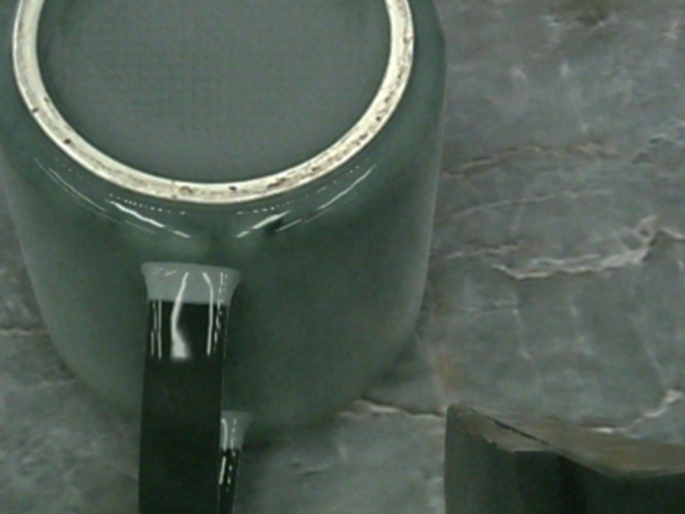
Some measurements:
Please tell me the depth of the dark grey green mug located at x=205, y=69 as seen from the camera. About 235 millimetres.
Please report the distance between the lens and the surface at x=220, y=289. Maybe 224 millimetres.
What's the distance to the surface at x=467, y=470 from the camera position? Close to 103 millimetres.
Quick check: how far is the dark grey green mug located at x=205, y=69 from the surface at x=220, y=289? Best guess: 40 millimetres.
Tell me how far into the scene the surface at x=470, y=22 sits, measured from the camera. Depth: 348 millimetres.
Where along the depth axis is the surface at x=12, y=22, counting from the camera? About 234 millimetres.
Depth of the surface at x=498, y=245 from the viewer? Close to 318 millimetres.
